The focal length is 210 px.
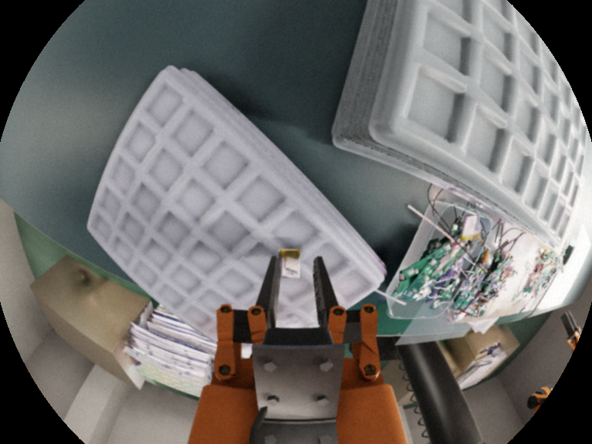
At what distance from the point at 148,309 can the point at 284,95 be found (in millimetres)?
1614

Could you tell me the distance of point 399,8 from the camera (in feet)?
0.214

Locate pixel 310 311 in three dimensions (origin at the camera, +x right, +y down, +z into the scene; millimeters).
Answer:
(18, 111, 246)

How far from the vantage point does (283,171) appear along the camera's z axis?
0.187 metres

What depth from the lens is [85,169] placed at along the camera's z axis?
0.214 metres

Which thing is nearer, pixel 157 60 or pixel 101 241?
pixel 157 60

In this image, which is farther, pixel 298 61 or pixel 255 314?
pixel 298 61

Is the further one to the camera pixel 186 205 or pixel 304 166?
pixel 304 166

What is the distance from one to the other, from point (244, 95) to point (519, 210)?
283 mm

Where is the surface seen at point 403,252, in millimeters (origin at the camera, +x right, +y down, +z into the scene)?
(149, 42, 264)

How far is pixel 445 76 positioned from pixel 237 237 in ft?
0.706

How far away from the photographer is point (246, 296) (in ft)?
0.751

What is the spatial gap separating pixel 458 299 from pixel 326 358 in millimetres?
374

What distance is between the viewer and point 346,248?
205mm

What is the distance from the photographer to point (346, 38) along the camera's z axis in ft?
0.544

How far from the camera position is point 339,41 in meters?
0.168

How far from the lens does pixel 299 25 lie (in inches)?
6.31

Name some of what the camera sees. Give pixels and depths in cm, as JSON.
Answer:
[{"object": "boards", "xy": [454, 248], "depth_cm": 21.3}, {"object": "carton", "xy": [75, 310], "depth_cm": 76.8}]
